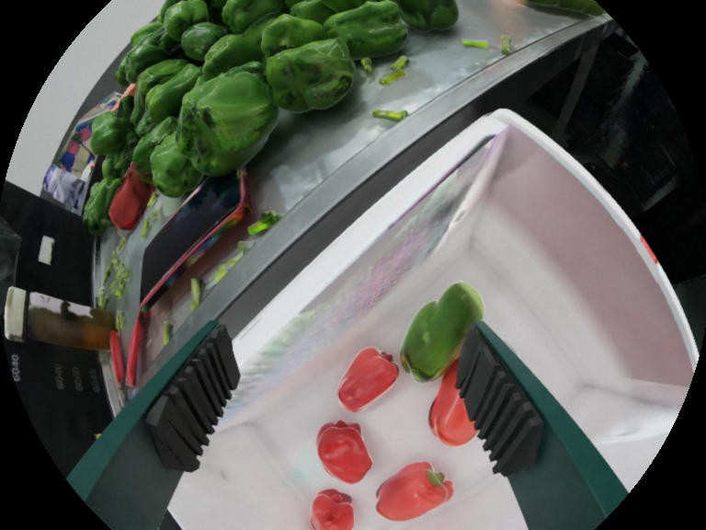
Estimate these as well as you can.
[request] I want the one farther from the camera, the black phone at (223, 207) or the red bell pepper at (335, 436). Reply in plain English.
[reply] Comparing the black phone at (223, 207) with the red bell pepper at (335, 436), the object at greater depth is the red bell pepper.
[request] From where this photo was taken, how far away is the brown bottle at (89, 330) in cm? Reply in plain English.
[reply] The distance between the lens and the brown bottle at (89, 330) is 19.9cm.
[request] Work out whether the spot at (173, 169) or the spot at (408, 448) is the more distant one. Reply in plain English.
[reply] Given the spot at (173, 169) and the spot at (408, 448), the farther one from the lens is the spot at (408, 448).
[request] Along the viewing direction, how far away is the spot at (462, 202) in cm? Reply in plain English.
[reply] The spot at (462, 202) appears at a camera distance of 18.2cm.
